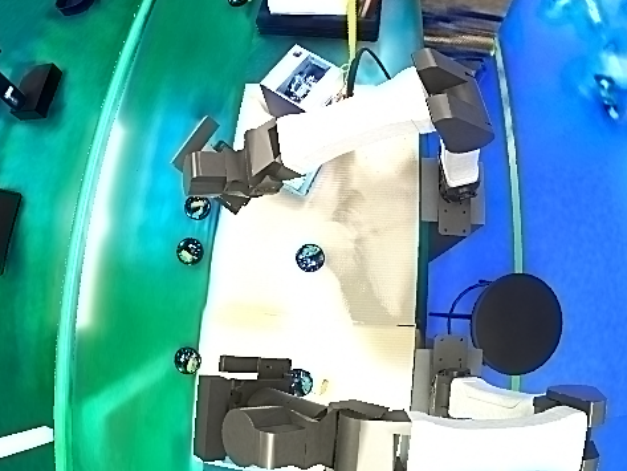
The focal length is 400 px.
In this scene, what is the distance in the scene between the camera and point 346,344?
2.518 ft

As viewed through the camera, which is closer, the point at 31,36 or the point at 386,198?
the point at 386,198

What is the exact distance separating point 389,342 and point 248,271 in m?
0.314

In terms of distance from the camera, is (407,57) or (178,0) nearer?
(407,57)

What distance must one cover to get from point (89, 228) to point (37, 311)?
0.839 ft

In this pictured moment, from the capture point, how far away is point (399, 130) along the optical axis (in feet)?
1.433

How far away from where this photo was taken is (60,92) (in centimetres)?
95.8

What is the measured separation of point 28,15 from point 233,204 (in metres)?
1.244

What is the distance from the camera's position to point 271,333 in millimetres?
783

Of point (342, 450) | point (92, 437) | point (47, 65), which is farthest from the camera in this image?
point (47, 65)

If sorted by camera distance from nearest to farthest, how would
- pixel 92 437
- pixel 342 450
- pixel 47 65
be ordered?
pixel 342 450 < pixel 92 437 < pixel 47 65

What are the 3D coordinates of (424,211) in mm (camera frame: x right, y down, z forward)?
(229, -48, 810)

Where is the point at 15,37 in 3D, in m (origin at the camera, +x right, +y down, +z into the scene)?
(-1.075, -0.678, 1.041)

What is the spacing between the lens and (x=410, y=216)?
0.808 meters

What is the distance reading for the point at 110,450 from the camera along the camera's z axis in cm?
75.6

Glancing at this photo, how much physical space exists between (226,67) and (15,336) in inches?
34.64

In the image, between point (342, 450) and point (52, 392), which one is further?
point (52, 392)

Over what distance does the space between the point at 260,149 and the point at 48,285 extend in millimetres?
724

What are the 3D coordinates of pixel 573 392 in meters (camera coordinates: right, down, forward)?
(0.284, 0.178, 0.360)

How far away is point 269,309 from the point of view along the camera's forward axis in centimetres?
79.2

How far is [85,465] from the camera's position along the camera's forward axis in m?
0.751

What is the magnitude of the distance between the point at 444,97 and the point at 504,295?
816mm

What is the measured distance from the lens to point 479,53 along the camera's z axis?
1580 millimetres
